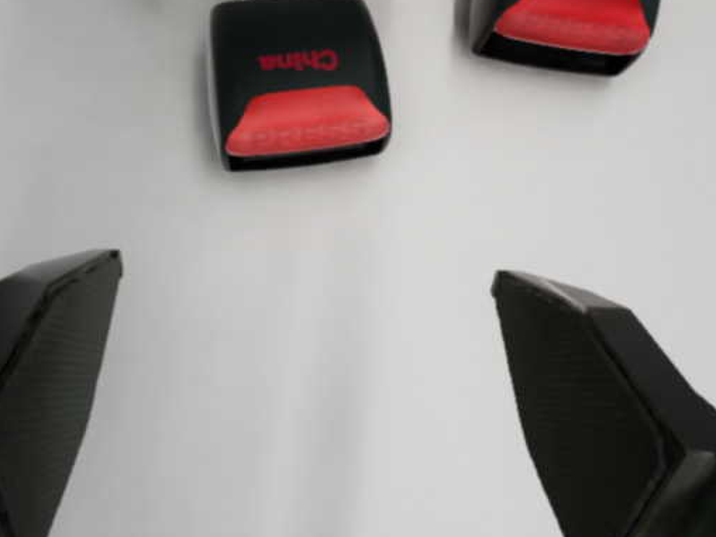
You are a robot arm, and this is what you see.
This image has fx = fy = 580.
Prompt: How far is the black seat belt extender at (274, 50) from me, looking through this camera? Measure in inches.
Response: 6 inches

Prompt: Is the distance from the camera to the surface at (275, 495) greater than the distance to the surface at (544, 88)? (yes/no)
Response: no

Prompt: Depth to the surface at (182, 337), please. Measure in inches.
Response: 7 inches

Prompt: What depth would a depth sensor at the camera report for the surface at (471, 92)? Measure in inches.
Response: 8 inches

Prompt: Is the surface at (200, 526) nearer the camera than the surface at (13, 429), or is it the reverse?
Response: the surface at (13, 429)

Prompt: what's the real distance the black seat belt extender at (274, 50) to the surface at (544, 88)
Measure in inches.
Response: 4 inches

